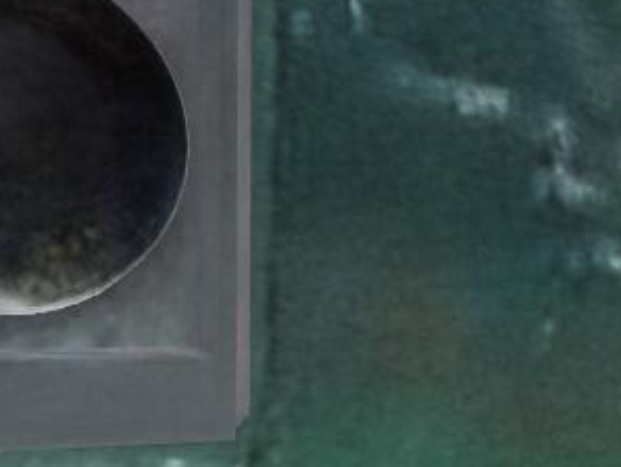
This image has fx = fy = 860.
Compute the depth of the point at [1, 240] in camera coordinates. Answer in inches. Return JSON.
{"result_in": 4.3}

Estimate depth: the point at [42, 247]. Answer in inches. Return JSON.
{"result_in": 4.3}

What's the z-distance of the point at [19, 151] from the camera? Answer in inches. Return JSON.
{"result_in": 4.3}

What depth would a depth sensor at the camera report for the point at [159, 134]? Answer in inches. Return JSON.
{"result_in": 4.6}

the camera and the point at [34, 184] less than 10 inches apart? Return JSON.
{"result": true}

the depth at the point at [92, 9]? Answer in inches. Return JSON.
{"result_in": 4.6}

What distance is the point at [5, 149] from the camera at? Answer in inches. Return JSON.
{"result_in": 4.3}

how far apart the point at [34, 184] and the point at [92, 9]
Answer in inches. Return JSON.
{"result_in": 1.0}

